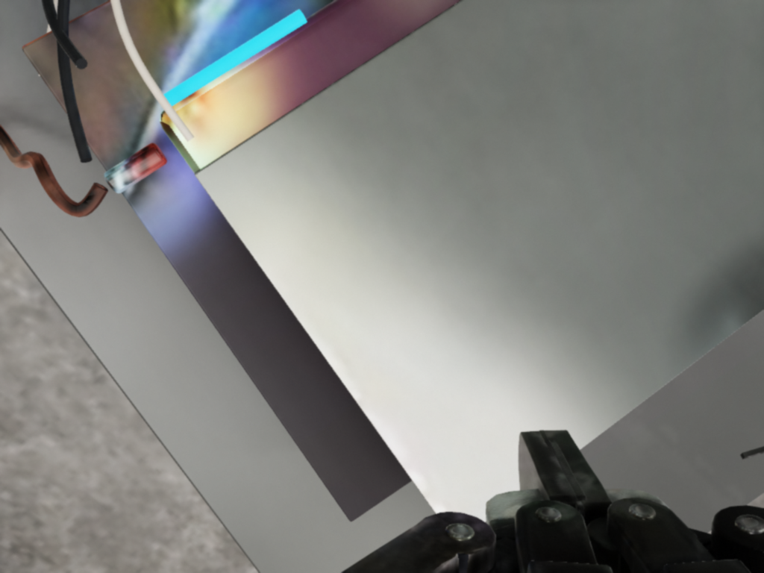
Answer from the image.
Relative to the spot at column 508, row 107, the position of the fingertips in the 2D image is lower.
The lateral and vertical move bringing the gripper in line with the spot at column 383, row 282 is 4.5 cm to the left and 2.2 cm up.
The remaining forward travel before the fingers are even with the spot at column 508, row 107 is 16.1 cm.
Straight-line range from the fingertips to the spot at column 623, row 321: 21.3 cm.
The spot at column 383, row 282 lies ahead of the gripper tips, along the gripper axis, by 14.8 cm.
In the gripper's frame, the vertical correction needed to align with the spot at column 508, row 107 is 10.2 cm up.
